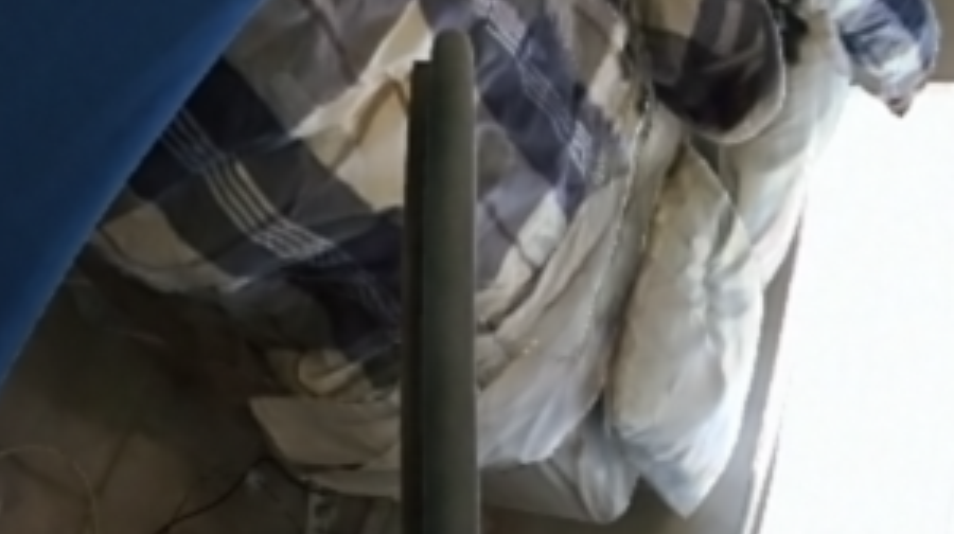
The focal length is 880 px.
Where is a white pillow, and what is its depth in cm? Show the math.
Location: (713, 325)
Opposite edges: (651, 485), (721, 187)
Apparent size = √((721 − 651)² + (485 − 187)²) = 306 px
Actual size ≈ 42.1 cm
Distance = focal length × actual size ÷ apparent size = 880 × 42.1 ÷ 306 = 121.1 cm
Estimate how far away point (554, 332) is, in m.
0.96
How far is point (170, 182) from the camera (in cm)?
73.5
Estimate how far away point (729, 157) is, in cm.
128.0
